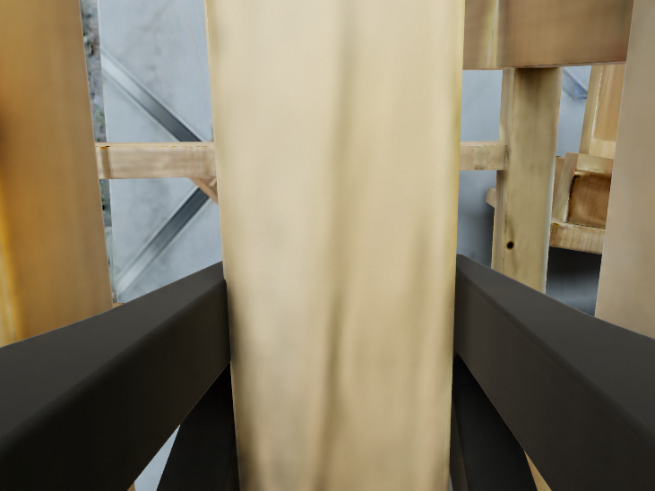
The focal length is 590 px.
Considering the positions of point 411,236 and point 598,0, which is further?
point 598,0

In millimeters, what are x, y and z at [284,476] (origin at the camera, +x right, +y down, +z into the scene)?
(-5, 27, 69)

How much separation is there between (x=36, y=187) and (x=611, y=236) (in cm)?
7.4

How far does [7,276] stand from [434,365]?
0.047m

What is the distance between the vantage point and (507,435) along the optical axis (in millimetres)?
67

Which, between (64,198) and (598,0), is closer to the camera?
(64,198)

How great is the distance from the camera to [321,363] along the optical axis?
2.56 inches

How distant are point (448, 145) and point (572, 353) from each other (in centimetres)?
2.6

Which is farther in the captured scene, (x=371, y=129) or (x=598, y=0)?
(x=598, y=0)

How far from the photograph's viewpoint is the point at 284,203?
0.060 meters

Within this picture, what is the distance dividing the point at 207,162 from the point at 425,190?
1.001 ft

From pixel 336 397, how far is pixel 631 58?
5.7 cm

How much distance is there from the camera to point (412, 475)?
0.068 meters

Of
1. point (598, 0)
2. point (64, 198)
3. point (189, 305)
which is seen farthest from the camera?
point (598, 0)

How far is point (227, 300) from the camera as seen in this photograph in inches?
2.53

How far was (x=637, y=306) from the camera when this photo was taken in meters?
0.072

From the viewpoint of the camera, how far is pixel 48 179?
7.2 centimetres

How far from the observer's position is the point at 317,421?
6.7 centimetres

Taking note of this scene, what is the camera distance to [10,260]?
6.5cm

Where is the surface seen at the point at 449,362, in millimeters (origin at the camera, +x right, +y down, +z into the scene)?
(14, 13, 65)

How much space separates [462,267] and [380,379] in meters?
0.016

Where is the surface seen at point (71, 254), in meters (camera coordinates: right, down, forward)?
(-0.033, 0.001, 0.078)

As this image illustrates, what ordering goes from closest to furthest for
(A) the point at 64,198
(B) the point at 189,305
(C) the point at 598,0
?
(B) the point at 189,305 → (A) the point at 64,198 → (C) the point at 598,0
